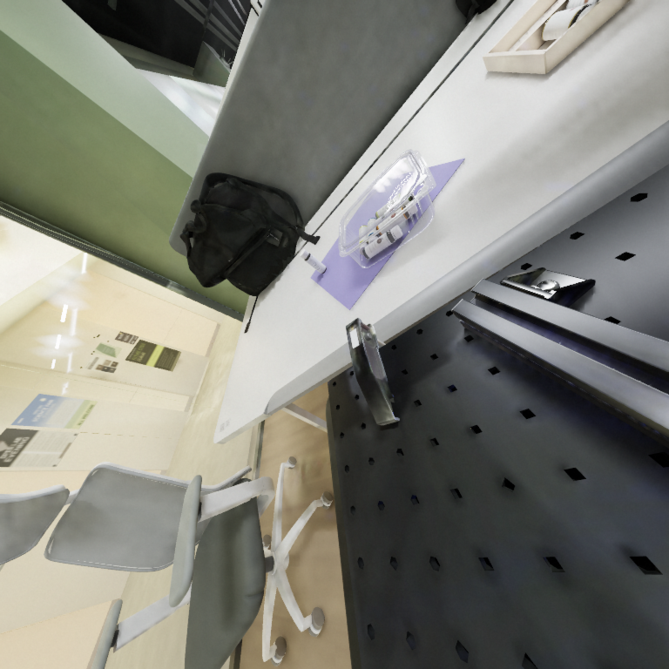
From where the picture was taken, the clear plastic container at x=407, y=178 is about 316 millimetres away.
From where the picture was taken, the surface at x=591, y=157 is about 207 millimetres away.
From where the picture was taken, the white bottle at x=560, y=21 is about 280 millimetres away.
From where the picture was taken, the wooden tray at x=541, y=58 is about 280 millimetres away.
From where the picture was taken, the chair at x=219, y=597 is about 722 millimetres away.
From where the picture was taken, the surface at x=405, y=268 is about 333 millimetres away.
